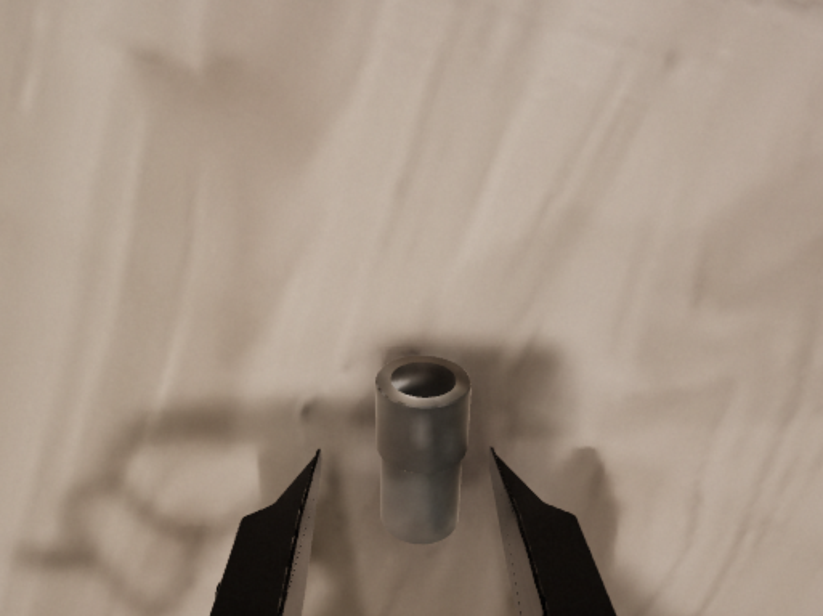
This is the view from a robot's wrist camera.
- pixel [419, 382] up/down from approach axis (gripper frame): up: 1.8 cm
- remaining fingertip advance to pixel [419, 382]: 0.6 cm
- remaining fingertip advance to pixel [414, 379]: 0.6 cm
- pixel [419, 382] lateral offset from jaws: right: 0.4 cm
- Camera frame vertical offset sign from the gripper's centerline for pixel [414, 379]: up
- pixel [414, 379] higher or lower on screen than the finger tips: higher
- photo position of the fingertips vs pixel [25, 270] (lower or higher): lower
